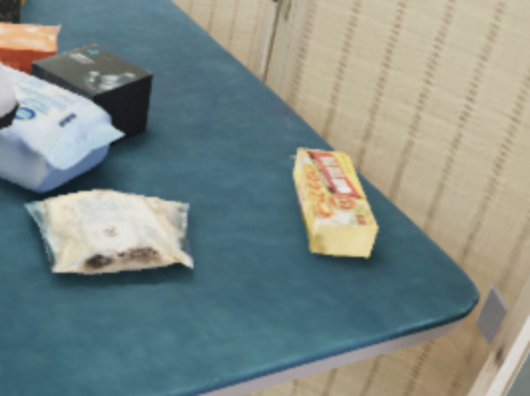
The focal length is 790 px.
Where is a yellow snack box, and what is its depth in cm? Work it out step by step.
Position in the image: (335, 199)
Edge pixels: (300, 210), (364, 193)
Size in the image = √((364 - 300)² + (210 - 193)²) = 66 px
Physical size ≈ 7.1 cm
Depth = focal length × physical size / size in the image = 790 × 7.1 / 66 = 85.0 cm
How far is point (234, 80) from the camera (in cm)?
111.8
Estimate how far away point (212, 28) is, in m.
1.721
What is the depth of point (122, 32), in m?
1.219
